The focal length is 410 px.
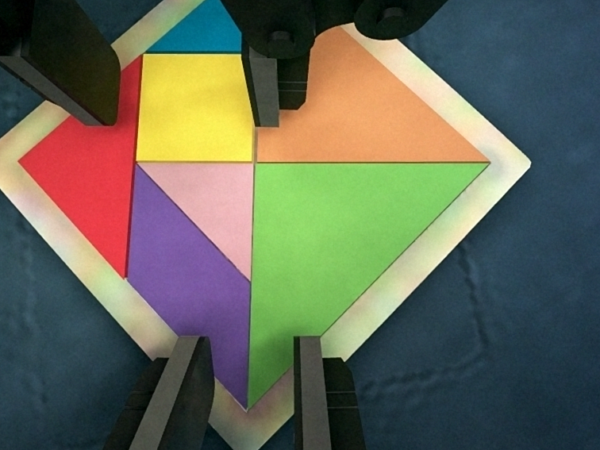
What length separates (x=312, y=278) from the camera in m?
0.117

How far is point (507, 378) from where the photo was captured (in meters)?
0.121

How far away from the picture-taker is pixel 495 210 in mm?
129

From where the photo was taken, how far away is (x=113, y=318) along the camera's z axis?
12.3 centimetres

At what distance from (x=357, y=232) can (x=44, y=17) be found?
0.090 metres

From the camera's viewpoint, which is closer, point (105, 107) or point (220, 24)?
point (105, 107)

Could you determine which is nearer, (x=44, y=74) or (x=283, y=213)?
(x=44, y=74)

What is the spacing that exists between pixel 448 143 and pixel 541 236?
42mm

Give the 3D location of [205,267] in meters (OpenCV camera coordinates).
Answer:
(-0.027, 0.012, 0.117)

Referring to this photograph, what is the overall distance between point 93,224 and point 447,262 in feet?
0.353

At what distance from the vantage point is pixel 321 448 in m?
0.073

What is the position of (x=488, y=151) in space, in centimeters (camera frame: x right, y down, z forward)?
(5.7, -2.2, 12.3)

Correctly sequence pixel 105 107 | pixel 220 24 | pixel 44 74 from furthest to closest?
pixel 220 24 → pixel 105 107 → pixel 44 74

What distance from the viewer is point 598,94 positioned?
13.5cm

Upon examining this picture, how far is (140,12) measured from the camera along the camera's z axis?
140mm

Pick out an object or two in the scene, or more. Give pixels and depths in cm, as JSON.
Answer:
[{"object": "green triangle tile", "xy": [321, 215], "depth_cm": 12.0}, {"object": "tangram puzzle tray", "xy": [346, 336], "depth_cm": 11.5}, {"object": "pink triangle tile", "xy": [231, 209], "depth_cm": 12.0}]

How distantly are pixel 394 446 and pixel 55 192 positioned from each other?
125mm

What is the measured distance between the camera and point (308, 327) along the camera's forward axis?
11.5 cm
